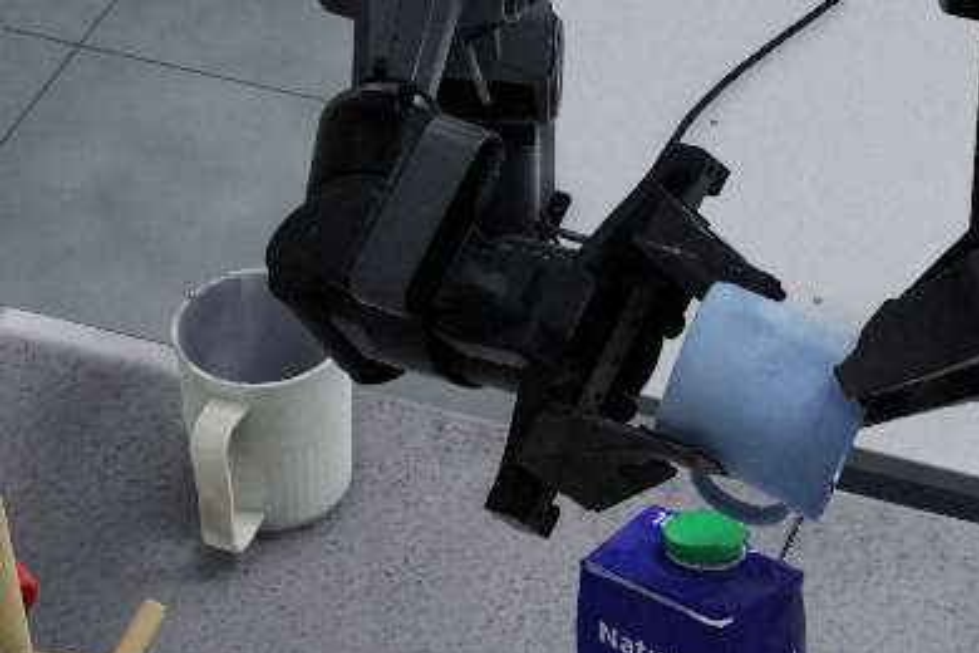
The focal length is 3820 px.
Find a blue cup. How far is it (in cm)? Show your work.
Position in the image: (764, 372)
Edge pixels: (670, 375), (850, 447)
Span in pixels = √((850 - 670)² + (447 - 375)²) = 194 px
Physical span ≈ 7.0 cm
Distance = focal length · physical span / span in pixels = 3820 · 7.0 / 194 = 137.8 cm
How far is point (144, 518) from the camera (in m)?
1.807
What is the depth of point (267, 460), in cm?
176.4
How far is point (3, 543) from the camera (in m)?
1.284
